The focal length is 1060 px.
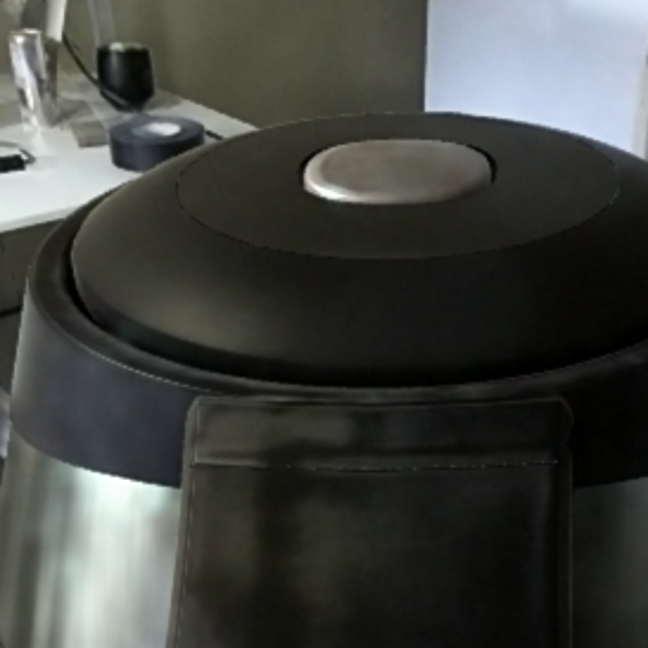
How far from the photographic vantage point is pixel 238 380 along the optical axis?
119 millimetres

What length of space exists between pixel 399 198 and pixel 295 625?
0.068 m

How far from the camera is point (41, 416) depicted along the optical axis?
5.43 inches

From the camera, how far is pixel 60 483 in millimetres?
135

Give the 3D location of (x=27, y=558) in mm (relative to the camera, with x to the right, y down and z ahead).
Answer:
(-40, 32, 143)

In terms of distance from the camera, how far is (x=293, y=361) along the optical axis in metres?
0.119

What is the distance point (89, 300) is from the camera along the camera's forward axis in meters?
0.141

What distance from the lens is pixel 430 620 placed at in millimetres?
91

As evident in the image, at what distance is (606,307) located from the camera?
0.123 m

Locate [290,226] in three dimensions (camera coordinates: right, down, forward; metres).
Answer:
(-0.004, -0.012, 0.138)

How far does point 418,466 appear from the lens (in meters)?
0.105

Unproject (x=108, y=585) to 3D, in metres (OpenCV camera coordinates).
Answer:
(-0.026, 0.032, 0.129)

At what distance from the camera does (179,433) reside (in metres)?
0.120
